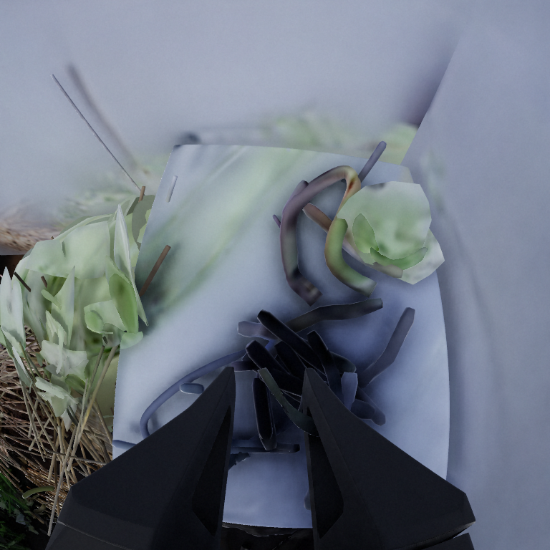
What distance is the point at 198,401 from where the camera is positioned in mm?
70

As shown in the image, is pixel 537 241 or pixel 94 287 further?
pixel 94 287

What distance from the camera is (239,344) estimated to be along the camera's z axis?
0.447 ft

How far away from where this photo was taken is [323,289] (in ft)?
0.488

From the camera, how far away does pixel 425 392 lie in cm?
12.7

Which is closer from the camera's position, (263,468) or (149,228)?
(263,468)

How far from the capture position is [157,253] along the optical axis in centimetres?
15.5

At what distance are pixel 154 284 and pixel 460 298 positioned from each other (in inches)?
7.20

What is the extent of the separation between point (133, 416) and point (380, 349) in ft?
0.447

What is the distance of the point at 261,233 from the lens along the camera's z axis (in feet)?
0.529

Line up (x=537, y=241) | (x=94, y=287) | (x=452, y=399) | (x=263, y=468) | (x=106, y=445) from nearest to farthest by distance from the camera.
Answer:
1. (x=537, y=241)
2. (x=263, y=468)
3. (x=452, y=399)
4. (x=94, y=287)
5. (x=106, y=445)

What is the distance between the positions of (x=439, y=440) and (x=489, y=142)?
0.548 feet

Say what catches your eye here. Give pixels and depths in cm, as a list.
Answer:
- cabbage leaf [392,213]: 13.6 cm

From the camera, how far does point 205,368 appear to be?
0.120 m

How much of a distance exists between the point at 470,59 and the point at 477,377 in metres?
0.188

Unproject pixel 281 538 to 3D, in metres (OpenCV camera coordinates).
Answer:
(0.008, 0.336, 0.237)

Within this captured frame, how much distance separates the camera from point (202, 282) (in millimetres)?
148

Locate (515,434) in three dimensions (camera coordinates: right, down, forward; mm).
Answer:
(113, 75, 79)
